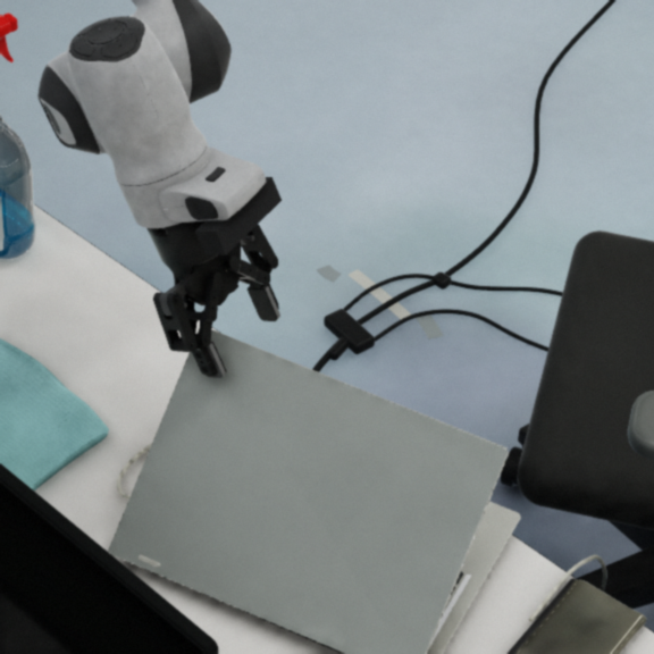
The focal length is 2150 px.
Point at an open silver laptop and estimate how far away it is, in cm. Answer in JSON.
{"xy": [279, 500], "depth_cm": 198.3}
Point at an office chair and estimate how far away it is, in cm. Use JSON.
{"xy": [653, 336], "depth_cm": 271.6}
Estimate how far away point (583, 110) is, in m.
3.85
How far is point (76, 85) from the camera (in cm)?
189.1
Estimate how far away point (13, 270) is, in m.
2.29
